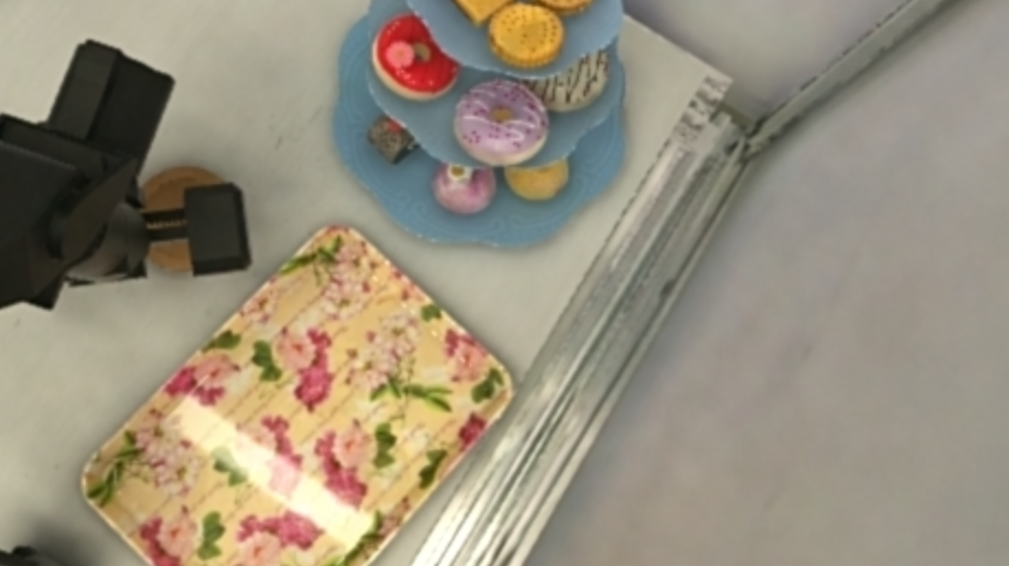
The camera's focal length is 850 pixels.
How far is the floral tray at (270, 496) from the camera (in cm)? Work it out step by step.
Actual span ≈ 21.4 cm
Edge pixels: (205, 344), (394, 533)
Span in pixels = √((394 − 205)² + (533 − 344)²) = 267 px
Distance = focal length × actual span / span in pixels = 850 × 21.4 / 267 = 68.1 cm
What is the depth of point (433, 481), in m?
0.677
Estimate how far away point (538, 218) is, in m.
0.734
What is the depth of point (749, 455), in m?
0.426
